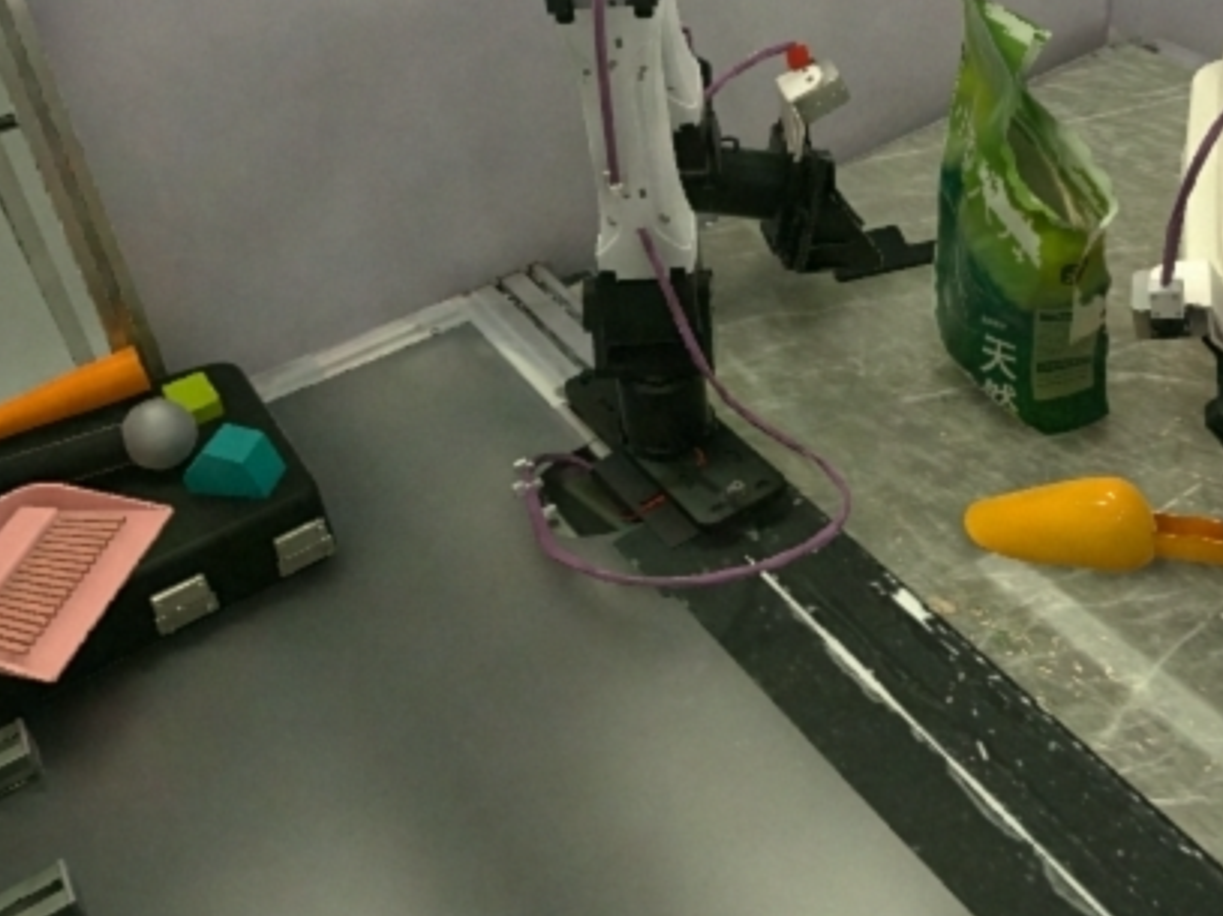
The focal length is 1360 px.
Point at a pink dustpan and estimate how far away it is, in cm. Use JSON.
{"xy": [82, 614], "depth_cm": 81.5}
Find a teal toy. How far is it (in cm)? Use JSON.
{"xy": [241, 451], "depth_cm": 88.4}
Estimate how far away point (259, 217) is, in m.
1.061
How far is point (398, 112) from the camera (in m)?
1.087
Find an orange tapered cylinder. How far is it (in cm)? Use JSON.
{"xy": [79, 385], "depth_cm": 96.9}
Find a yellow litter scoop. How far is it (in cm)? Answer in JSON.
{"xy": [1113, 527], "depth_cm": 84.9}
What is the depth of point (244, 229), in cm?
105.8
